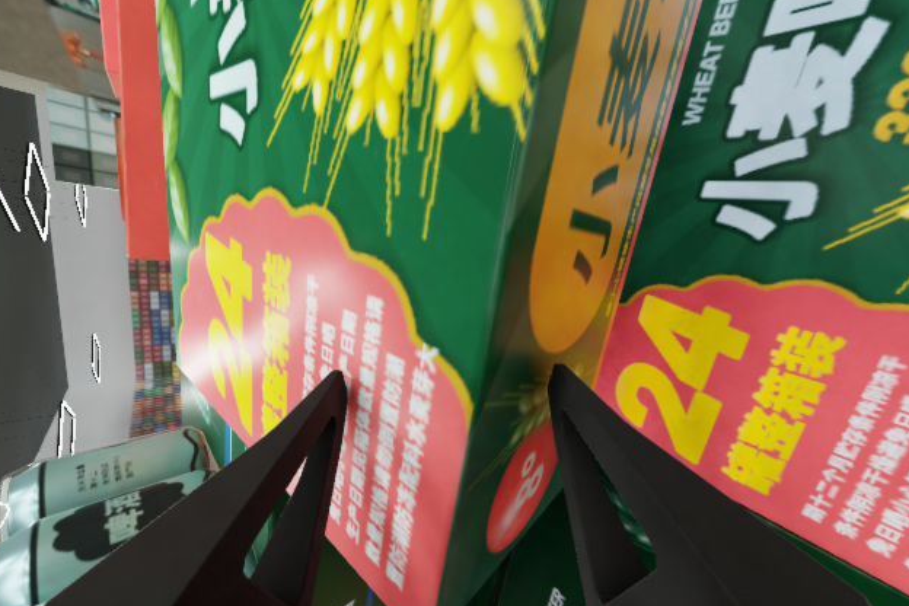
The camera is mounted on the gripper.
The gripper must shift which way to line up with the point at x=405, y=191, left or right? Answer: Left
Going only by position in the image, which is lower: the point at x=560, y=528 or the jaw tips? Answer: The point at x=560, y=528
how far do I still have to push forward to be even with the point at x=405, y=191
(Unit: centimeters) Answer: 1.8 cm
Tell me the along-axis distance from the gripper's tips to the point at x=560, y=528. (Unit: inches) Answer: 1.3 in
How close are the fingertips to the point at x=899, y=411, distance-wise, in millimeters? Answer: 228 mm
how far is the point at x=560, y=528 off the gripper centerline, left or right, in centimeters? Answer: 10.2 cm to the right
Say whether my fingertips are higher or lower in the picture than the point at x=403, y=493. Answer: Higher
